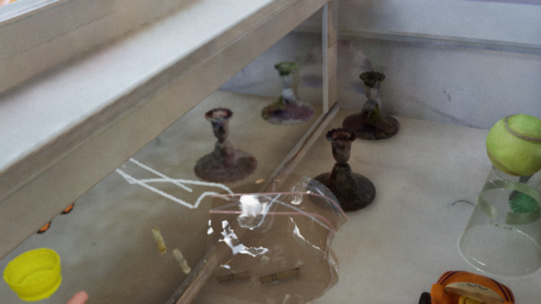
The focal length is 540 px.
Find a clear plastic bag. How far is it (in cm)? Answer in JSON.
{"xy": [263, 218], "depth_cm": 54.2}
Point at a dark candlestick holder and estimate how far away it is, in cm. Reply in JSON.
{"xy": [352, 196], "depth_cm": 71.3}
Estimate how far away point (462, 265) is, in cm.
60.9
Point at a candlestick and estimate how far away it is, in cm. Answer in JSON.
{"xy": [375, 122], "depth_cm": 87.2}
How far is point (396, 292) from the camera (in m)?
0.581
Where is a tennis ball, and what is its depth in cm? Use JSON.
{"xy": [505, 138], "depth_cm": 53.6}
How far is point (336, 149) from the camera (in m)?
0.699
